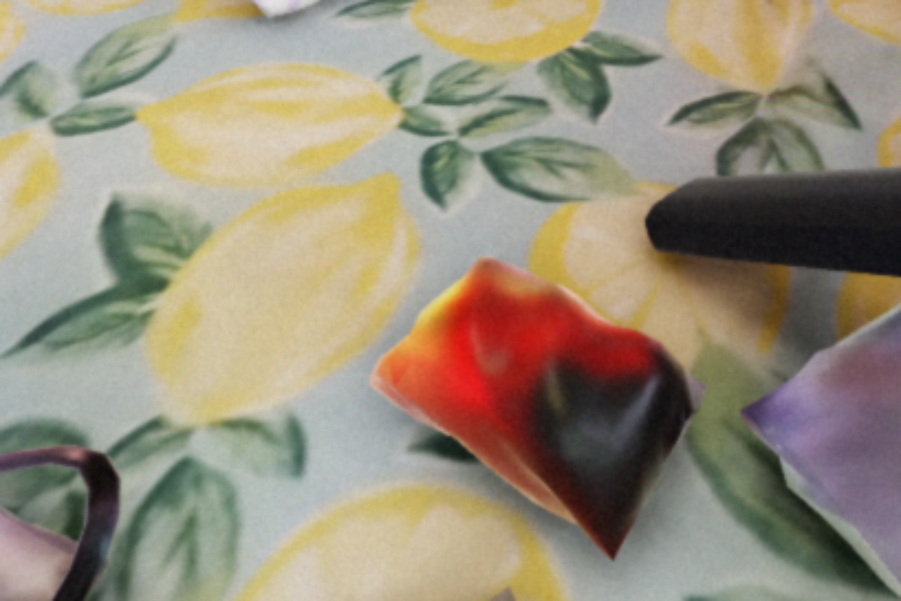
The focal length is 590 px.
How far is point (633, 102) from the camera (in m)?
0.21
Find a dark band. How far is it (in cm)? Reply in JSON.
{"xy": [102, 536], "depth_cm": 9.6}
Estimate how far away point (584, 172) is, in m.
0.19
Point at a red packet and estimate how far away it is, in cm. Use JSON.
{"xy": [593, 456], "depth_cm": 10.1}
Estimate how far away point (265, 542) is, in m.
0.12
